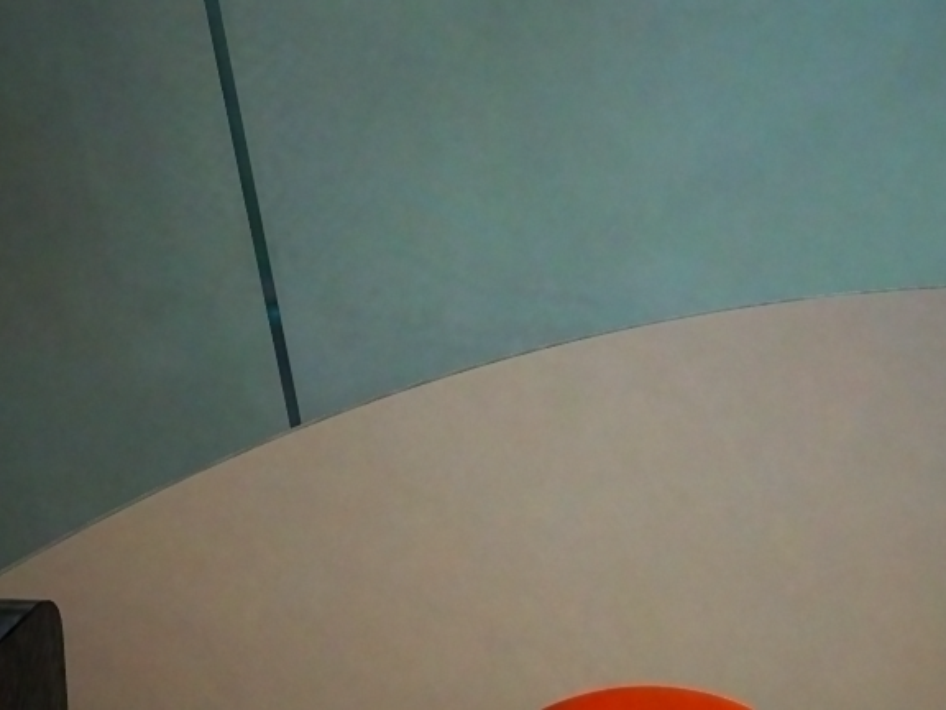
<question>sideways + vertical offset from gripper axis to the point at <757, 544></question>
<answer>Right: 5.0 centimetres, then down: 5.9 centimetres</answer>
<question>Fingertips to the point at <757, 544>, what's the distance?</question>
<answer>29.0 centimetres</answer>
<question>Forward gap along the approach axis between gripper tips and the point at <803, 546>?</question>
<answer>27.8 centimetres</answer>
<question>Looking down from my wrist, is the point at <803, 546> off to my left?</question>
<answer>No</answer>
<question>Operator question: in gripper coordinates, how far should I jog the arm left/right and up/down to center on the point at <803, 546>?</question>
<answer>Right: 6.4 centimetres, then down: 6.0 centimetres</answer>
